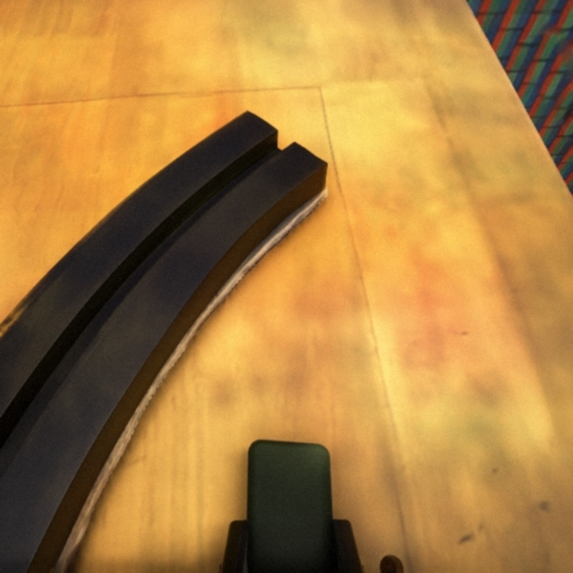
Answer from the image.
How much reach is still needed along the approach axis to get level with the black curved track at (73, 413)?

1.9 cm

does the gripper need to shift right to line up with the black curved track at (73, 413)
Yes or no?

no

